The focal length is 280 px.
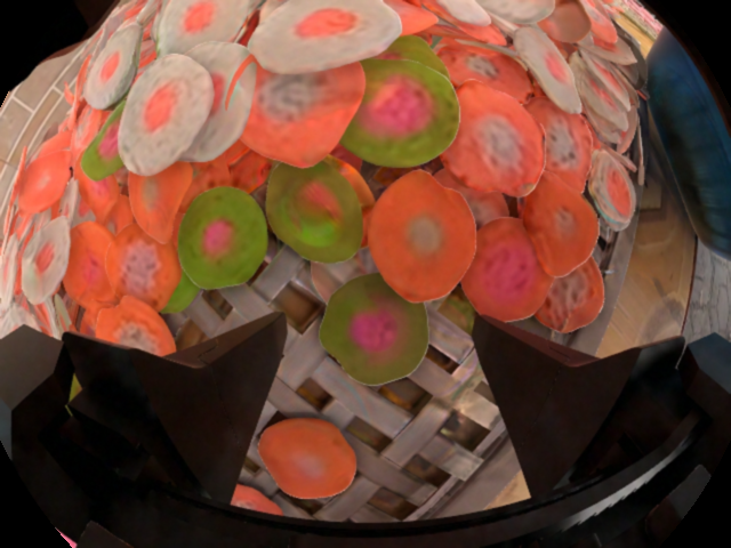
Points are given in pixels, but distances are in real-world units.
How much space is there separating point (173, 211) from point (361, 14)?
0.449ft

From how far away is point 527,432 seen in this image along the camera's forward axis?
64 mm

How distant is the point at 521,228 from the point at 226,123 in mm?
168

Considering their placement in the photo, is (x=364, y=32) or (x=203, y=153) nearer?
(x=364, y=32)

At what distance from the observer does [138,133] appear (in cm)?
9.7

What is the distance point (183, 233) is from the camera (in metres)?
0.150

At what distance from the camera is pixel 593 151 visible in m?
0.145

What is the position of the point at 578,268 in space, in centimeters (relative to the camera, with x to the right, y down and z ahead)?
(13.8, -0.3, 14.2)

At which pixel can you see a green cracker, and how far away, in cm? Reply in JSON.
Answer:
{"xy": [360, 323], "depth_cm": 15.0}

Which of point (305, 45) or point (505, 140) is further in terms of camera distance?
point (505, 140)

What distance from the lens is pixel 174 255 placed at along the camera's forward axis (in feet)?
0.495

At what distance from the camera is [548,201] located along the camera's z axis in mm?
135

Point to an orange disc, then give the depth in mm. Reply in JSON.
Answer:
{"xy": [492, 279], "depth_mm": 147}

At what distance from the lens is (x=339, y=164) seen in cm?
12.7

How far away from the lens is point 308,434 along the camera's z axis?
144 millimetres

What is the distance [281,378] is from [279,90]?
6.16 inches

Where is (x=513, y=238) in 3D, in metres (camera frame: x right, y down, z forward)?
(0.086, -0.021, 0.145)

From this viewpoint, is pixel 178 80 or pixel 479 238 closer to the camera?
pixel 178 80

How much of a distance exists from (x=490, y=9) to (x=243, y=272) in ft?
0.800
